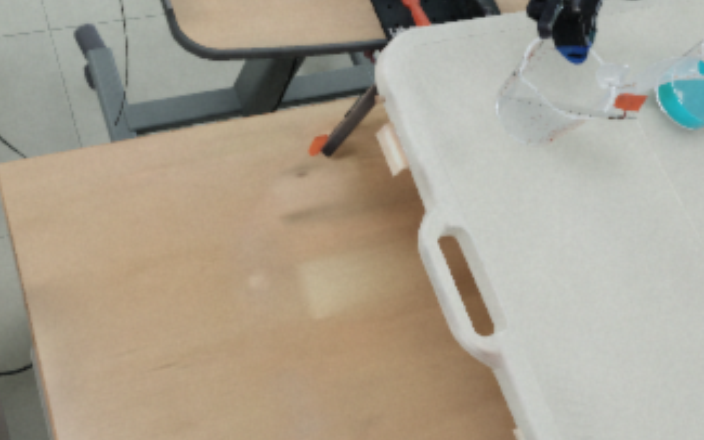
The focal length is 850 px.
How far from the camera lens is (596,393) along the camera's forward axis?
83.0cm

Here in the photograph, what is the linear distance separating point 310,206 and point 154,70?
38.00 inches

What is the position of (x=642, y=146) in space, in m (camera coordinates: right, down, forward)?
(0.306, -0.081, 0.961)

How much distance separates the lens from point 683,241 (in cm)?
93.2

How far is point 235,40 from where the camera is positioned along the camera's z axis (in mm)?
1073

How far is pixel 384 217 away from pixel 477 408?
243 mm

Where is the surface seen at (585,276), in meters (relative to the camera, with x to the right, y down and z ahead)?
(0.222, 0.052, 0.873)

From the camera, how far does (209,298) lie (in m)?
0.953

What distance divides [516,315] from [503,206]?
108 mm

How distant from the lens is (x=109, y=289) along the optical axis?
914 mm

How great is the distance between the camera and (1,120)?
1.688 meters

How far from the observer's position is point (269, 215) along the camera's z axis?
1.016 m

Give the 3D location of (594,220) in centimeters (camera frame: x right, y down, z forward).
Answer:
(23.9, -0.2, 90.1)

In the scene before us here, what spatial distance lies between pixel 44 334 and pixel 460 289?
49.7 cm

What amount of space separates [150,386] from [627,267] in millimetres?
497

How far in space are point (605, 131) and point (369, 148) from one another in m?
0.288

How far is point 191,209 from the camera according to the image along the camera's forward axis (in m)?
0.982

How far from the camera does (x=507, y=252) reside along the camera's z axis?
85.0 centimetres
